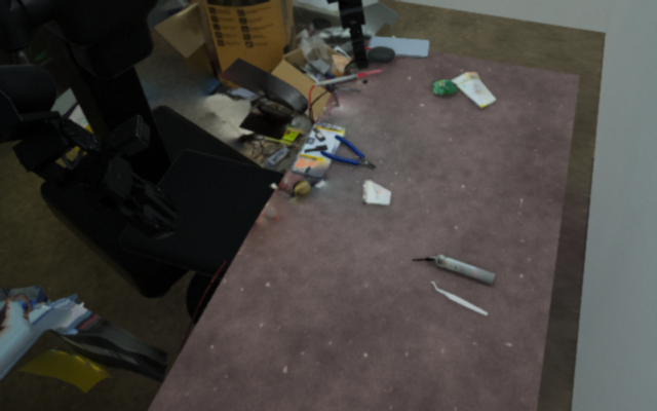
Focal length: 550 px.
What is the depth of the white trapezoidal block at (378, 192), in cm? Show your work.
True span ≈ 5.7 cm
Endpoints: (363, 191), (390, 193)
Apparent span = √((390 - 363)² + (193 - 191)²) = 27 px
Depth = focal length × true span / apparent span = 550 × 5.7 / 27 = 116.1 cm
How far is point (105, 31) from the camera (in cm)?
125.5
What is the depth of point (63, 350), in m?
1.264
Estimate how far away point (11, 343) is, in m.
1.022
